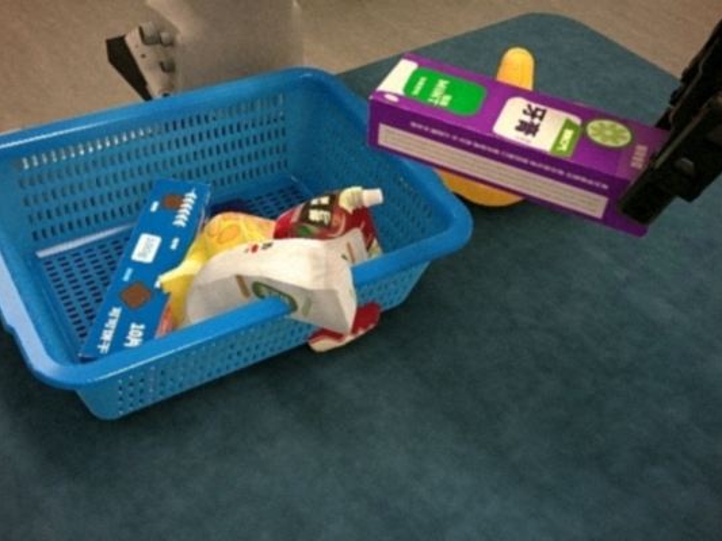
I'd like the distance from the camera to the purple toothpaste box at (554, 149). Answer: Somewhere near 459 millimeters.
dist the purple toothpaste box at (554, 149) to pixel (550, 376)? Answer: That's roughly 273 millimeters.
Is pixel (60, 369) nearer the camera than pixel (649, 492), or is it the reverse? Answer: Looks like pixel (60, 369).
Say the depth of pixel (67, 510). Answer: Looks like 546 millimeters.
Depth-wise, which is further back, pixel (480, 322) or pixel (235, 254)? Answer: Pixel (480, 322) is further away.
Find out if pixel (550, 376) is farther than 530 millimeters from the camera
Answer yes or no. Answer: Yes
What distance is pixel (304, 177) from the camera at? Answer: About 810 millimeters.
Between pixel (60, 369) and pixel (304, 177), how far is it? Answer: About 372 millimeters, straight-line.
